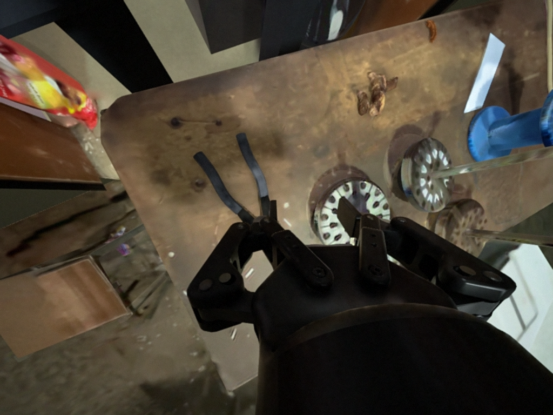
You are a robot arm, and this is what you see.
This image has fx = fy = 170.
Input: Distance from the beige cable at (550, 71) to the snips at (217, 179)?
1. 85 centimetres
2. 49 centimetres
Output: 1
Input: Tell me the distance from the viewpoint to the surface at (57, 0).
1. 22 centimetres
2. 12 centimetres
Output: 1
Input: Say which is more distant from the camera: the beige cable at (550, 71) or the snips at (217, 179).
1. the snips
2. the beige cable
Output: 2
Input: Say which is more distant from the camera: the surface at (142, 85) or the surface at (49, 2).
1. the surface at (49, 2)
2. the surface at (142, 85)
Output: 2
Input: How far from the camera would you say the surface at (411, 323) is?
1. 10 centimetres
2. 17 centimetres
3. 3 centimetres
4. 6 centimetres
Output: 3
Input: The white strip at (486, 65) — depth?
1. 38 centimetres
2. 5 centimetres
3. 19 centimetres
4. 9 centimetres
Output: 1
Input: Distance from the surface at (49, 2) to the white strip at (486, 65)?
1. 38 centimetres
2. 79 centimetres
Output: 2
